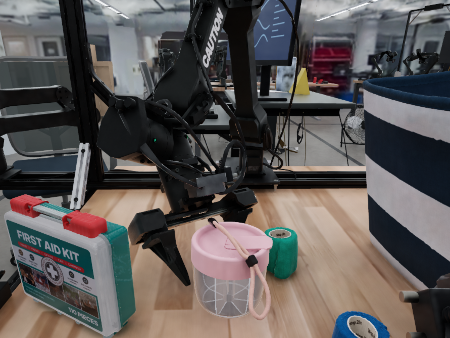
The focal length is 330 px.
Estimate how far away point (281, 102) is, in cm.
120.4
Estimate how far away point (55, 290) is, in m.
0.36
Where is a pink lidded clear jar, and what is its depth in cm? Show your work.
Position in the image: (233, 251)
Endpoints: (229, 318), (232, 222)
Apparent size = sqrt((232 - 229)^2 + (318 - 222)^2) = 96 px
Real size: about 11.5 cm
Depth = focal length * real size / apparent size = 330 * 11.5 / 96 = 39.5 cm
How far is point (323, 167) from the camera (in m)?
0.94
